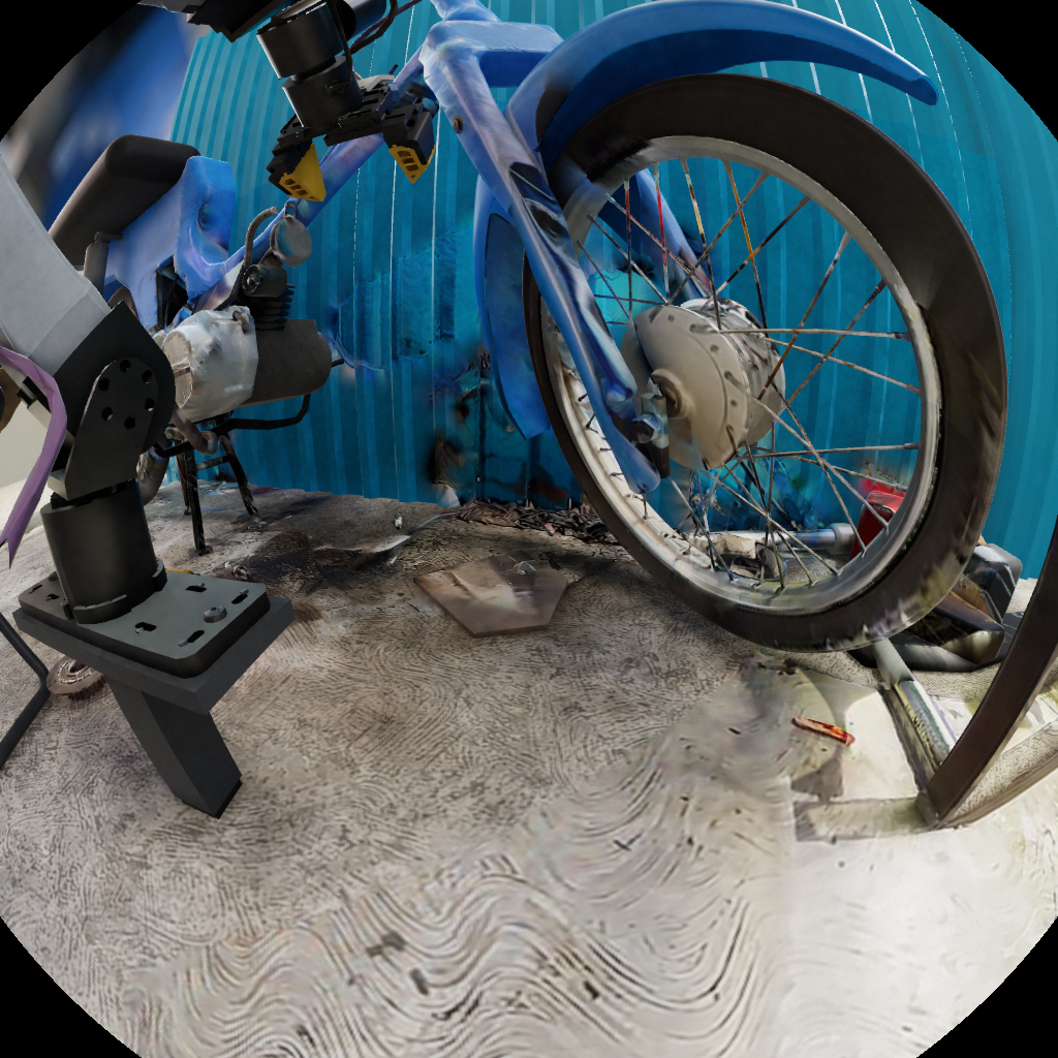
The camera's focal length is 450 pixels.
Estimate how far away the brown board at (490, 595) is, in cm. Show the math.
Actual size ≈ 16.1 cm
Opposite edges: (435, 603), (567, 585)
Size in the image = √((567 - 435)² + (603 - 585)²) = 133 px
Distance from the camera = focal length · actual size / size in the image = 450 · 16.1 / 133 = 54.5 cm
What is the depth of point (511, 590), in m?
0.537
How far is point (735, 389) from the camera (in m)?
0.294
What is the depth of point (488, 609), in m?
0.495
